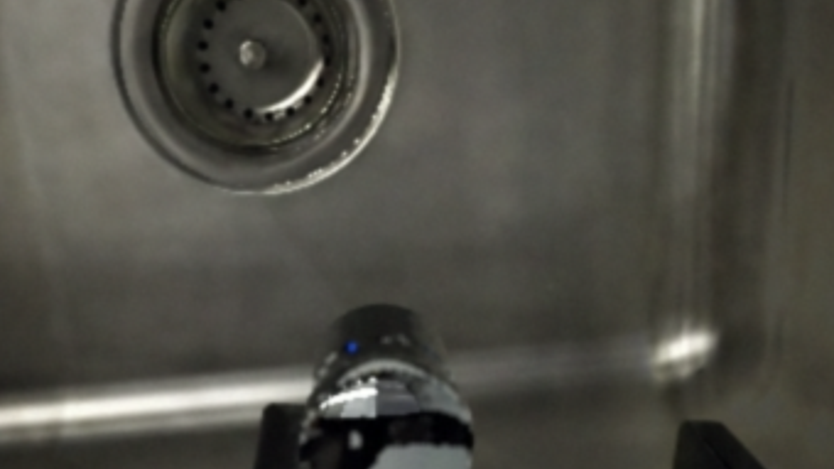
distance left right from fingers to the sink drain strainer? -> left: 0.056 metres
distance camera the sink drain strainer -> 0.440 metres
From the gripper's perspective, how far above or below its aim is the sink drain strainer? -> up: 0.056 metres
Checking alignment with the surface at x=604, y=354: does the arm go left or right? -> right
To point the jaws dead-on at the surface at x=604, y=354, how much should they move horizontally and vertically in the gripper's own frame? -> right: 0.101 metres, down: 0.082 metres
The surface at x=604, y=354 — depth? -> 0.457 metres
